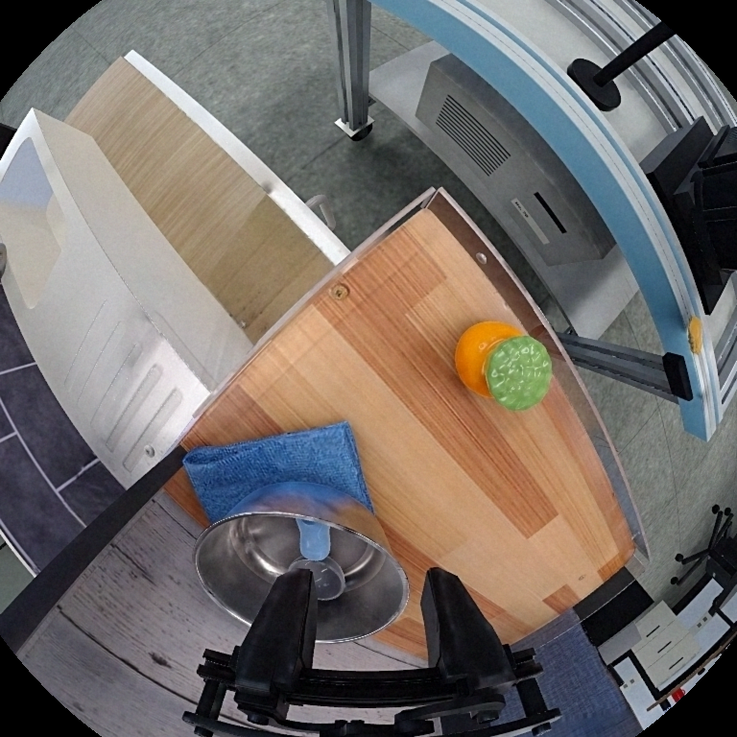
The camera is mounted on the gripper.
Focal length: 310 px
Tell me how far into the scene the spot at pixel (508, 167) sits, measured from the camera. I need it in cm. 34.7 centimetres
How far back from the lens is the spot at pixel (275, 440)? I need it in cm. 16.1 centimetres
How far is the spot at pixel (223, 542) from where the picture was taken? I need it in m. 0.153 metres
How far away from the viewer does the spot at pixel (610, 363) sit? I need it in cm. 37.3 centimetres
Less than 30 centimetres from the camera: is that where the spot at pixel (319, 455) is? yes
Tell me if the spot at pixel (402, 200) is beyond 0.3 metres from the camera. yes
